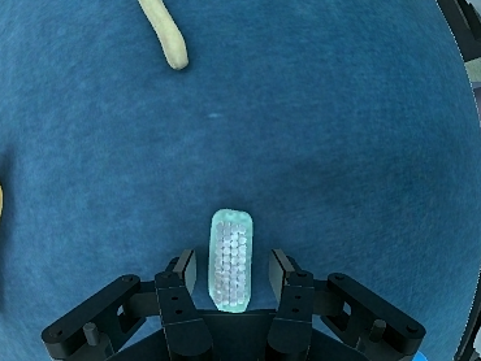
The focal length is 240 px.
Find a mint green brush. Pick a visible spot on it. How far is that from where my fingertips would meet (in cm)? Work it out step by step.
Where the fingertips would meet: at (232, 265), depth ~ 15.2 cm
Mint green brush: at (226, 275), depth ~ 15.0 cm
Forward = object depth - fingertip depth = 15.0 - 15.2 = -0.2 cm
Right of the fingertips ~ -0.4 cm
Down from the fingertips ~ 0.6 cm
Total distance = sqrt(forward**2 + right**2 + down**2) = sqrt((-0.2)**2 + (-0.4)**2 + 0.6**2) = 0.7 cm
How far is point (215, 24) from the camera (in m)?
0.135
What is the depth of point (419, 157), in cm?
14.5
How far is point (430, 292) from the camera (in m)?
0.168
